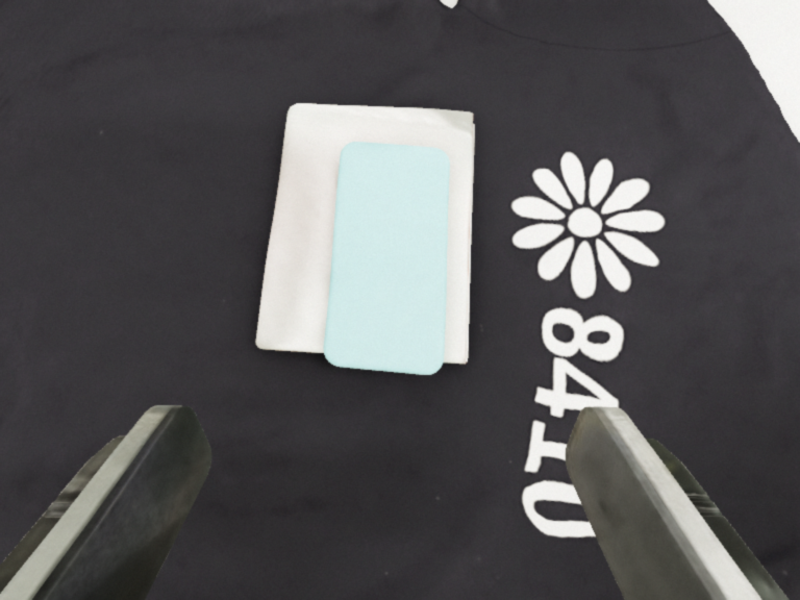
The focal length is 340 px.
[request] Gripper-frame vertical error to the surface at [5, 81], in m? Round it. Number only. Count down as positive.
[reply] -0.07
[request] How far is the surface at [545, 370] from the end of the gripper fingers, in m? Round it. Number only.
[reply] 0.17
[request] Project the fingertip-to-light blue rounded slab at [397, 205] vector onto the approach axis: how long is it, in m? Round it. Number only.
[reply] 0.14
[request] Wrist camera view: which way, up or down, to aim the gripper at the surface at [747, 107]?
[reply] up
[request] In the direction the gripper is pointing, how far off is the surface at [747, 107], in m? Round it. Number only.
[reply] 0.24
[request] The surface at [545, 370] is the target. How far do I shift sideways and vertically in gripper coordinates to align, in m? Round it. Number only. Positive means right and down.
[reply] [0.10, 0.09]
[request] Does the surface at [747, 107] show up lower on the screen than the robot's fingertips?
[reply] no
